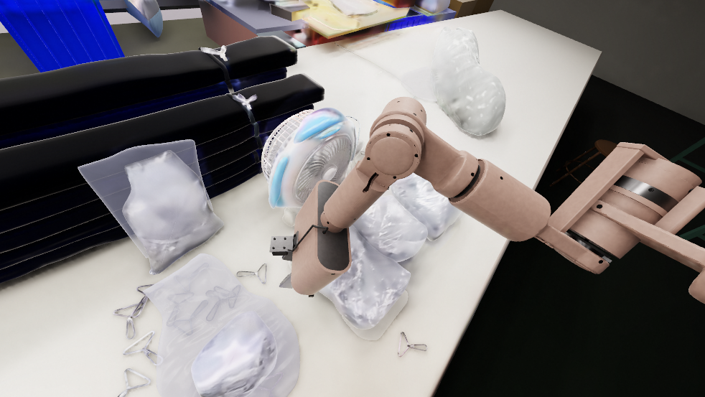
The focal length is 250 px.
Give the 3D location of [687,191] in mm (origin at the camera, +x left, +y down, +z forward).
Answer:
(-351, -8, 251)

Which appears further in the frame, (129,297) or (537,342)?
(537,342)

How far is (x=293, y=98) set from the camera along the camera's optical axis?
0.665 metres

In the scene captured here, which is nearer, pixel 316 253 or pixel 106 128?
pixel 316 253

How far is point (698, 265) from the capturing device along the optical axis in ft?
0.712

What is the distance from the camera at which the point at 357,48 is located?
1504mm

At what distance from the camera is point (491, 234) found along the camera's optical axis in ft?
2.516

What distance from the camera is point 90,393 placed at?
40.4 centimetres

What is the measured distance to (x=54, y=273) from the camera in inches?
19.64

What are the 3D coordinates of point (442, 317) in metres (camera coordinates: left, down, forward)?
(-0.212, 0.280, 0.577)

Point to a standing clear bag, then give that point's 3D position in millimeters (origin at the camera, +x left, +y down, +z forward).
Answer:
(151, 177), at (362, -38, 456)

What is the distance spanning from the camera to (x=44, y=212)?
1.392 ft

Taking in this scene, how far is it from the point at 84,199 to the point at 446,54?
150.6 cm

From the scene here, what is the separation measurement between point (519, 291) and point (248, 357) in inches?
65.80

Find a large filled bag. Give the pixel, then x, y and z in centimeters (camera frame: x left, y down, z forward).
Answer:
(474, 101), at (-53.7, -42.5, 107.6)

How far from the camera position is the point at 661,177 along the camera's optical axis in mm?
254

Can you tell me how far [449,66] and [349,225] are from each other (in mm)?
1244

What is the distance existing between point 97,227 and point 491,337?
1649 millimetres

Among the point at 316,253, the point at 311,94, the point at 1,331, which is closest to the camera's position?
the point at 316,253
